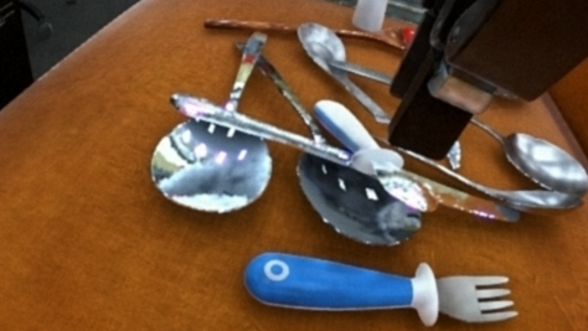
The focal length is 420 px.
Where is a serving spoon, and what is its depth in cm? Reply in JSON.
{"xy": [231, 165], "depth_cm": 23.5}
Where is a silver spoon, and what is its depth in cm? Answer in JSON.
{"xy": [526, 202], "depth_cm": 24.8}
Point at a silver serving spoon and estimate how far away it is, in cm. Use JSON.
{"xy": [556, 166], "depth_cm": 28.3}
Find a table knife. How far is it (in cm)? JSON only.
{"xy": [191, 102], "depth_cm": 24.5}
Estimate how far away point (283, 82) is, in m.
0.297
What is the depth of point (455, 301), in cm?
18.0
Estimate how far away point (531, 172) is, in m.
0.281
